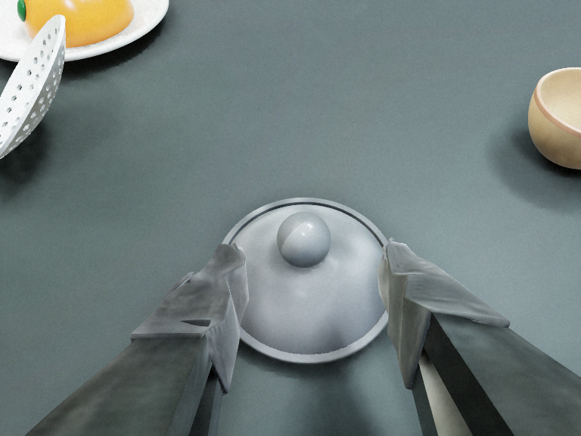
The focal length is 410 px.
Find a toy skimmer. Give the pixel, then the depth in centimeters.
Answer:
(15, 129), 13.1 centimeters

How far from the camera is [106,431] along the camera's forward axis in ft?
0.162

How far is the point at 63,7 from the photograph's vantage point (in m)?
0.198

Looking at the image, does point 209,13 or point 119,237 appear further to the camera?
point 209,13

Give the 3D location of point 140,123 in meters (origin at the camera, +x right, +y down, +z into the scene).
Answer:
(-0.066, -0.041, 0.177)

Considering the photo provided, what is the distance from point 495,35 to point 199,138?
16.7 cm

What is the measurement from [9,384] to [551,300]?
6.31 inches

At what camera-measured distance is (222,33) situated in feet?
0.724

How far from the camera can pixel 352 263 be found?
11.7cm

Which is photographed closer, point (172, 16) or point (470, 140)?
point (470, 140)

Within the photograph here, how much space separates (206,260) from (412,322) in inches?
3.08

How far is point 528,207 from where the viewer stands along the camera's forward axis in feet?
0.482

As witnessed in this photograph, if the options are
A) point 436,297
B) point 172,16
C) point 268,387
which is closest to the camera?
point 436,297

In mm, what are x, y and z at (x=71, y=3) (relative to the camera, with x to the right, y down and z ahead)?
(-107, -105, 199)

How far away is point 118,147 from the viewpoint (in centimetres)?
16.8

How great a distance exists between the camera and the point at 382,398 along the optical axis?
0.109m

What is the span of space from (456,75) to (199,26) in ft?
0.458

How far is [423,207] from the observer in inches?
5.82
